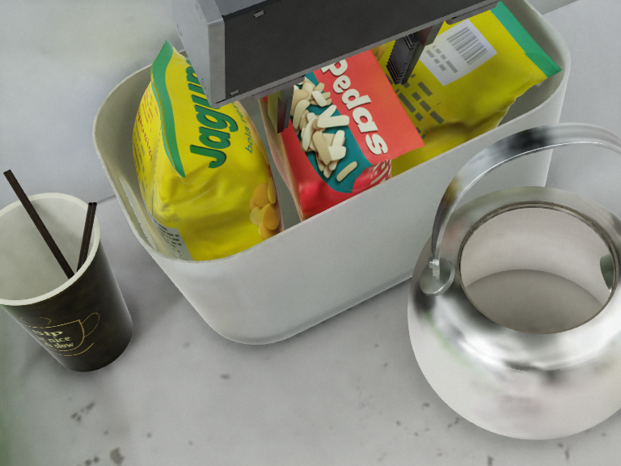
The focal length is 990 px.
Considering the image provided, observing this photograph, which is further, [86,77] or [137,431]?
[86,77]

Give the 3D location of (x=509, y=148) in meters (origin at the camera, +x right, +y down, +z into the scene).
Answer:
(0.085, -0.036, 0.427)

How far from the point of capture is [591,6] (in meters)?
0.700

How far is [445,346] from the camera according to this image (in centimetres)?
47.2

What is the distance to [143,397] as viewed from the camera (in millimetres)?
572

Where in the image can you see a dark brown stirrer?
(86, 228)

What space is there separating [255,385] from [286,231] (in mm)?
110

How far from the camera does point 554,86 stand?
0.568 metres

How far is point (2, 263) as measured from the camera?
55.8 centimetres

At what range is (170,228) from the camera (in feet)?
1.762

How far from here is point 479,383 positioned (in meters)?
0.467

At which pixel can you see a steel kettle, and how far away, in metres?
[497,278], 0.569 metres

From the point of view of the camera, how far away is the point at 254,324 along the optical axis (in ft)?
1.813

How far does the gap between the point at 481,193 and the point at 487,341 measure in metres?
0.119

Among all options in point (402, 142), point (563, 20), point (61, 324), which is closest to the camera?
point (402, 142)

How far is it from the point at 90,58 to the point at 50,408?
0.676ft

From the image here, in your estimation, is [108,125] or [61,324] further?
[108,125]

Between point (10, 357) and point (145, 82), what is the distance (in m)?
0.186

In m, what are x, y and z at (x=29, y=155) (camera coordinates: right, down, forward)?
(-0.176, -0.048, 0.623)
